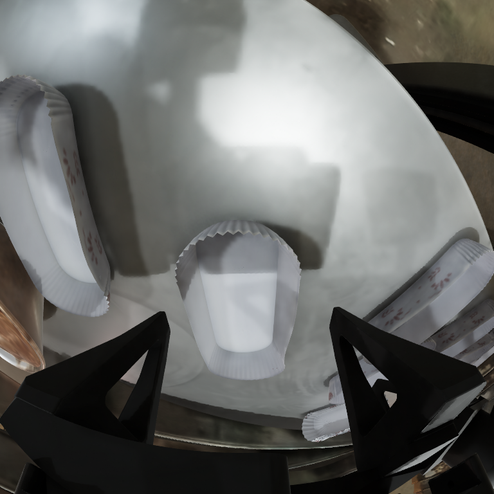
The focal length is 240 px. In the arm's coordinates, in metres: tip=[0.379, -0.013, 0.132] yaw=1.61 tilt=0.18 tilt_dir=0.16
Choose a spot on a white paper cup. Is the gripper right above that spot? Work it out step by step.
White paper cup: pixel (247, 288)
Where the gripper would land: (246, 267)
Offset right in the image ≈ 0.000 m
Offset up in the image ≈ -0.018 m
Image right, in the arm's axes = (cos(yaw), sin(yaw)) = (cos(1.61), sin(1.61)) = (-0.039, 0.999)
Image up, in the arm's axes = (-sin(yaw), cos(yaw)) = (-0.999, -0.039)
Move = offset right × image right + offset up × image up = 0.000 × (-0.039, 0.999) + (-0.018) × (-0.999, -0.039) = (0.018, 0.001) m
Target = tip + move = (0.379, -0.013) + (0.018, 0.001) = (0.397, -0.012) m
Distance to move = √(0.018² + 0.001²) = 0.018 m
Lined up (within 0.02 m)? 0.018 < 0.02, so yes
